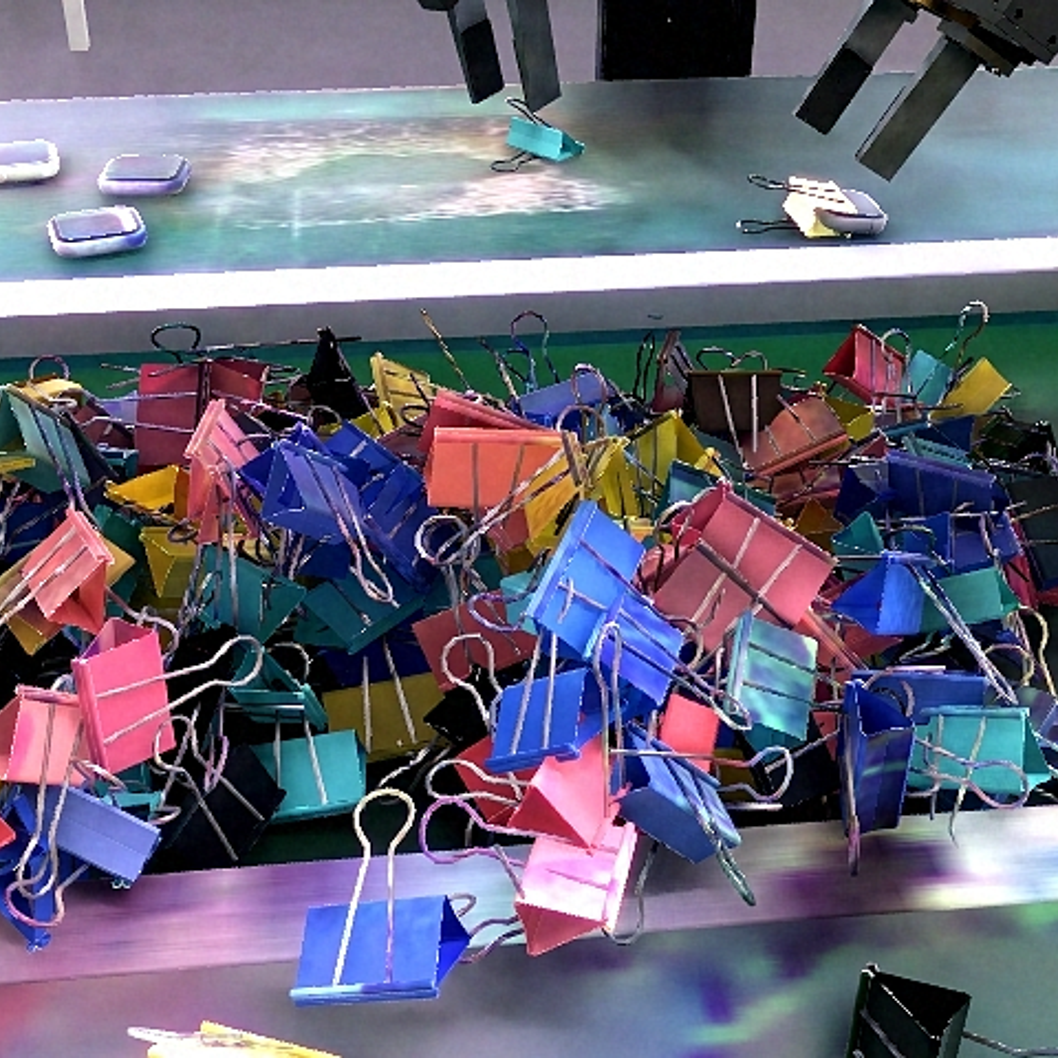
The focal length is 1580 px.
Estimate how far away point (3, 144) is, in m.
0.980
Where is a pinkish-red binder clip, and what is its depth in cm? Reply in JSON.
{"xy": [750, 547], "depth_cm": 52.2}
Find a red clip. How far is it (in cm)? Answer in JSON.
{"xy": [461, 417], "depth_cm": 52.8}
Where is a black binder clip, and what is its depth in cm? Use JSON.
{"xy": [327, 389], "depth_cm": 62.3}
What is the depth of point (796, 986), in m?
0.452
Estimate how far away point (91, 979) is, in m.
0.455
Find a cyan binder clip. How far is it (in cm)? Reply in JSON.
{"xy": [556, 144], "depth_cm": 97.5}
